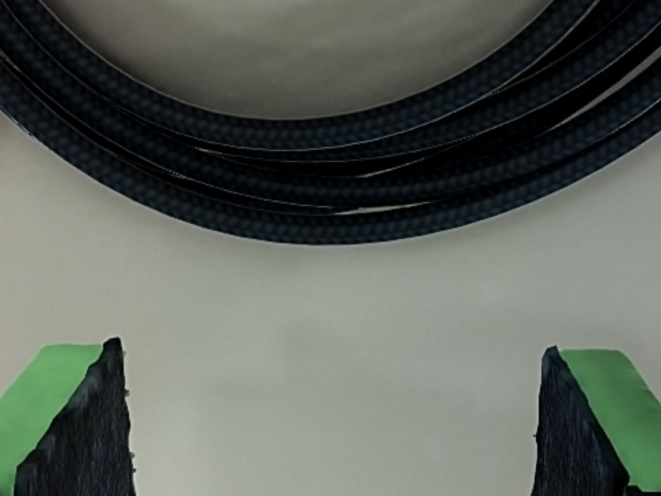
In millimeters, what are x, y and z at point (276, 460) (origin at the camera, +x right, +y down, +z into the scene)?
(-10, 42, 225)

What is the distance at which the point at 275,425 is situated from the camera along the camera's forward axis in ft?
0.721

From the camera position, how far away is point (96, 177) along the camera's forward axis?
0.167 meters

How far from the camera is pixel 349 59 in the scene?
179 mm

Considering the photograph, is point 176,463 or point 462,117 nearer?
point 462,117

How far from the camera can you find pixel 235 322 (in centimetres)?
20.7

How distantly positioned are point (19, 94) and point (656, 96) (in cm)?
8.8

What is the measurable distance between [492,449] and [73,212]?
0.298 feet

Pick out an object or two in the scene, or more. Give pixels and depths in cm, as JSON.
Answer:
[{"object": "black coiled usb cable", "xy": [481, 172], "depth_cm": 16.6}]

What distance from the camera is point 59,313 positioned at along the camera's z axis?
0.679 feet

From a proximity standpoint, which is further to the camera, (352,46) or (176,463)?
(176,463)

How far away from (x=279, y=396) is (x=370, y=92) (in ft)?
0.211

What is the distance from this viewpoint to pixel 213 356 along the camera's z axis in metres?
0.211

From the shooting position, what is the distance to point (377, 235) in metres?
0.168

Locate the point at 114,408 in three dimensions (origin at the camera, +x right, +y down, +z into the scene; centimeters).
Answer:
(-2.2, 1.7, 12.0)

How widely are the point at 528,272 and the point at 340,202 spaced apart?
0.044m

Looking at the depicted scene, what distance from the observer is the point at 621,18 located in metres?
0.156

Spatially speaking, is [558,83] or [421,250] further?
[421,250]
